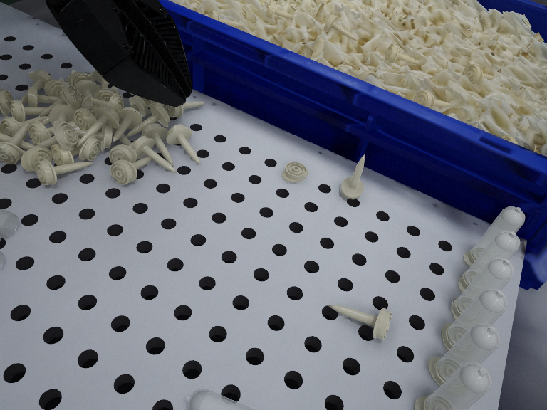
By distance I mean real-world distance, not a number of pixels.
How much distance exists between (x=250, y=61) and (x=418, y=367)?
289 mm

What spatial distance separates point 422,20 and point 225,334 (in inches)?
17.77

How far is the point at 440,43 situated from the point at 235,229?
13.88 inches

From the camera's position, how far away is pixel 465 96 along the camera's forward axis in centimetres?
39.3

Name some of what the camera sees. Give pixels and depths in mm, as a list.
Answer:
- cream spike cap (288, 174): 348 mm
- cream plastic spike (349, 185): 345 mm
- standing capped tube (474, 378): 201 mm

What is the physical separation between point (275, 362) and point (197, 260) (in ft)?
0.270

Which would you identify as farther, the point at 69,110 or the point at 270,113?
the point at 270,113

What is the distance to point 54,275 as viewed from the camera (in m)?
0.267

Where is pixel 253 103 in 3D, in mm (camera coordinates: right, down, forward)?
(-20, -98, 436)

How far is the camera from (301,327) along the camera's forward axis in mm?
265

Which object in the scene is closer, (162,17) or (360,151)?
(162,17)

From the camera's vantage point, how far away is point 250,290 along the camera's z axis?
0.913 feet

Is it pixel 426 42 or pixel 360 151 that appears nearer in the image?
pixel 360 151

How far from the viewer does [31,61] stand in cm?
41.6

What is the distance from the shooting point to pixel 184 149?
0.354m

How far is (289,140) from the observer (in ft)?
1.268

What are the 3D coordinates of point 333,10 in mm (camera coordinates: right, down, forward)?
(68, -219, 507)

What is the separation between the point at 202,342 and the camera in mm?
251
